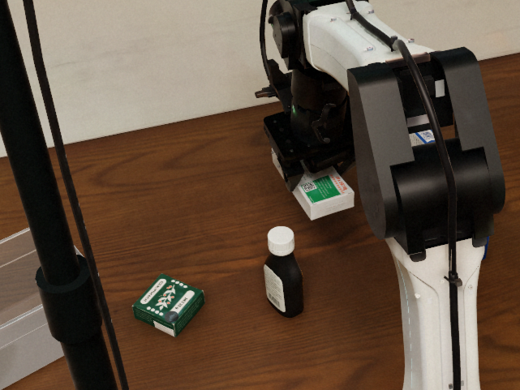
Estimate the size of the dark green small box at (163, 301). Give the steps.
Physical span ≈ 6.7 cm
Endpoints: (143, 292), (193, 316)
Span in the image = √((193 − 143)² + (316 − 292)²) = 55 px
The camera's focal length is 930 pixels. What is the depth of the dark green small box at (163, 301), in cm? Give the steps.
Distance from the camera = focal length × physical span ÷ span in the image = 930 × 6.7 ÷ 55 = 113.3 cm
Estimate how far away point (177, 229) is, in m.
1.253
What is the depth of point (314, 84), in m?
0.918
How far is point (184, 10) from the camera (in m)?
1.360
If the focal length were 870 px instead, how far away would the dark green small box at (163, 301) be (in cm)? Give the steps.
Distance from the camera = focal length × physical span ÷ span in the image = 870 × 6.7 ÷ 55 = 106.0 cm
